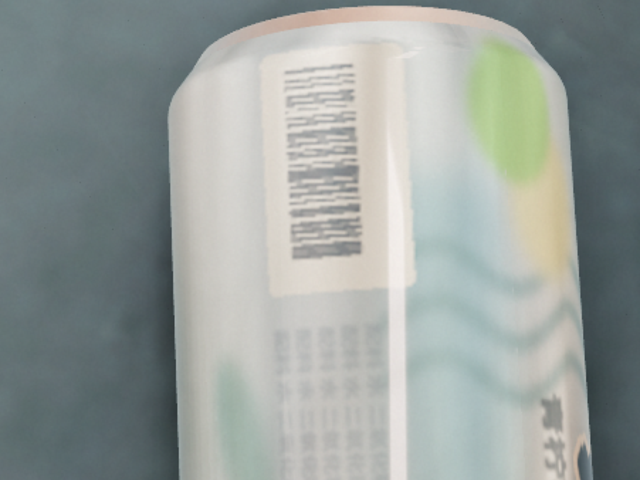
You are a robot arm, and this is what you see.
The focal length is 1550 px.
How do the spot at pixel x=185, y=22 and the drink can near x=304, y=405 compare, which is closer to the camera?
the drink can near x=304, y=405
Is the camera more than 10 centimeters away from the spot at pixel x=436, y=307?
yes
What's the range from the camera to the spot at pixel x=528, y=467?
19.2 centimeters
How far does the camera sit from the spot at pixel x=355, y=199?
19.2 centimeters
How far would I have to move to get from the spot at pixel x=381, y=465 to the drink can near x=304, y=405 in a straight line?
1.2 centimeters
